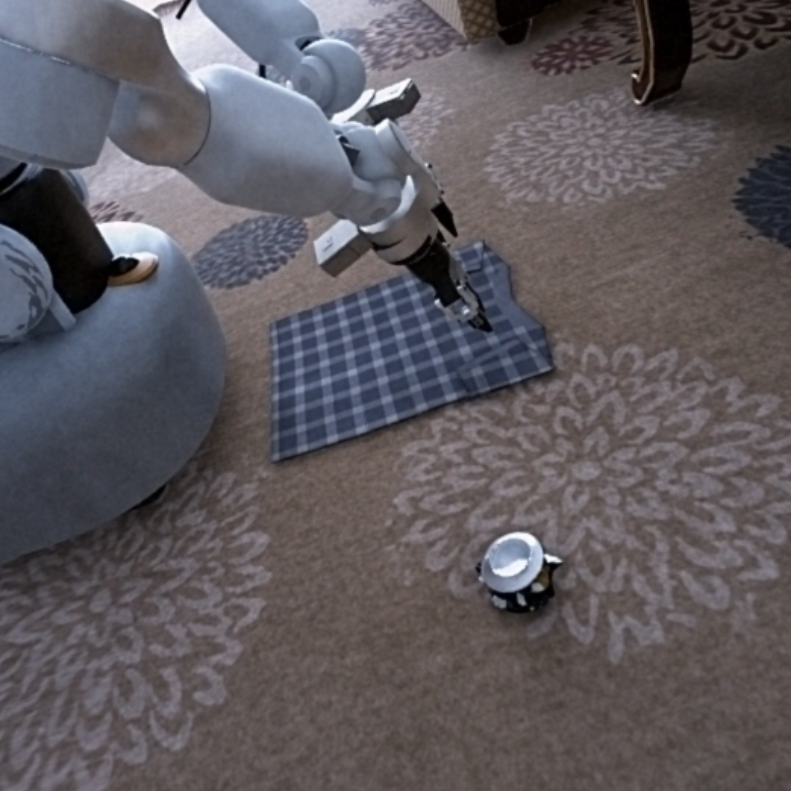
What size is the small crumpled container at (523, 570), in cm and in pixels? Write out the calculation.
Real size ≈ 7.1 cm
Opposite edges: (488, 550), (550, 599)
Size in pixels = √((550 − 488)² + (599 − 550)²) = 79 px
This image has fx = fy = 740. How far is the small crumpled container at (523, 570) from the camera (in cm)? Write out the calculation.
Depth = focal length × real size / size in pixels = 740 × 7.1 / 79 = 66.5 cm
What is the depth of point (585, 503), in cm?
78.8
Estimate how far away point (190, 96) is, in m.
0.52
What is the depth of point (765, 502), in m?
0.72
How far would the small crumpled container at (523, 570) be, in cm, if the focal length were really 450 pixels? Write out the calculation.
Depth = focal length × real size / size in pixels = 450 × 7.1 / 79 = 40.4 cm
